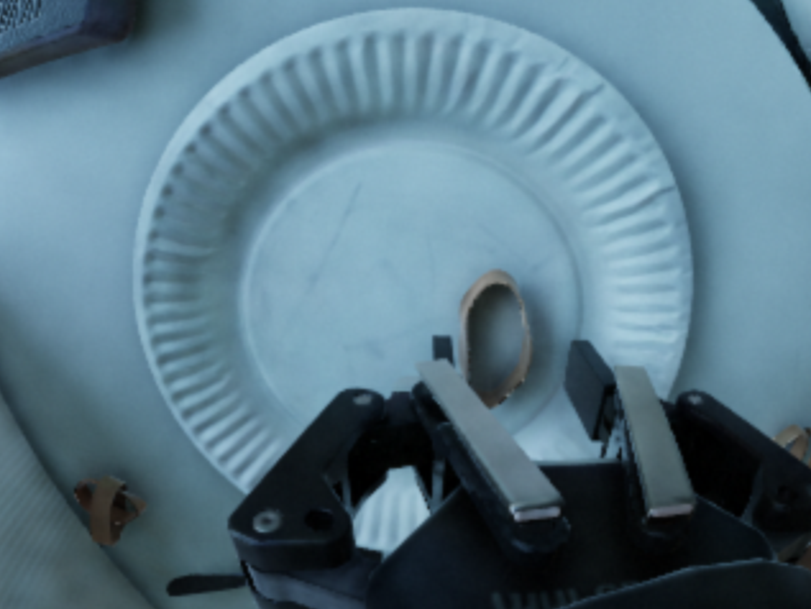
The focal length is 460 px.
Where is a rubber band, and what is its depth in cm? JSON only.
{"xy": [466, 300], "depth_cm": 17.0}
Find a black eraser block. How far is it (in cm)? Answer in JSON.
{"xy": [85, 11], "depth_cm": 9.9}
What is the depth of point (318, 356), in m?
0.184
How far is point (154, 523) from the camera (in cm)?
23.2
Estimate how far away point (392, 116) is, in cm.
14.8
